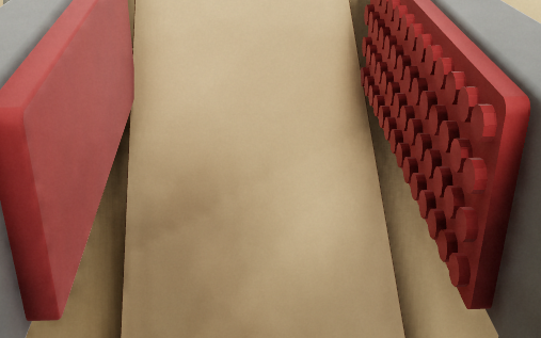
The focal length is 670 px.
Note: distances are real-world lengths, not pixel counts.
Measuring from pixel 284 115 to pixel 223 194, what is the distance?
0.016m

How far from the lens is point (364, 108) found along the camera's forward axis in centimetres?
10.8

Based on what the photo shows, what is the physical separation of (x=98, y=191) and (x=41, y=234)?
0.023 meters

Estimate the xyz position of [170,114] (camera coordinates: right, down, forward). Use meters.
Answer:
(-0.016, -0.009, 0.107)

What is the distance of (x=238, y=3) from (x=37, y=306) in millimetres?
65

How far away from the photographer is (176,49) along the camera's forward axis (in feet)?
0.355

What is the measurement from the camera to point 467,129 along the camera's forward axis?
6.2 cm

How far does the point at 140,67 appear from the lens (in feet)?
0.353

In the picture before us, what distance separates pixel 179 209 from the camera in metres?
0.105

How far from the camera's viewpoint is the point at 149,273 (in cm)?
10.4

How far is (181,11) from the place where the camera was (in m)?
0.109

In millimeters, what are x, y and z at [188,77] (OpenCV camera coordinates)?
(-13, -15, 108)

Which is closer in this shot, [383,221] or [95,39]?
[95,39]

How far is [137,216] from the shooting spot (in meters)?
0.105

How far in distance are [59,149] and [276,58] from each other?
54 millimetres

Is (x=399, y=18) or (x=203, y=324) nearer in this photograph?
(x=399, y=18)

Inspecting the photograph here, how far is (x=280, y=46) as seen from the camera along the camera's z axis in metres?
0.109

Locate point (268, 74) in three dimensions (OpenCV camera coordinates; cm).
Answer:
(0.0, -1.5, 10.8)

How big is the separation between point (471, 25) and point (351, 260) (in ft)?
0.159

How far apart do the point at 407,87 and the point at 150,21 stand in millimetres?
48
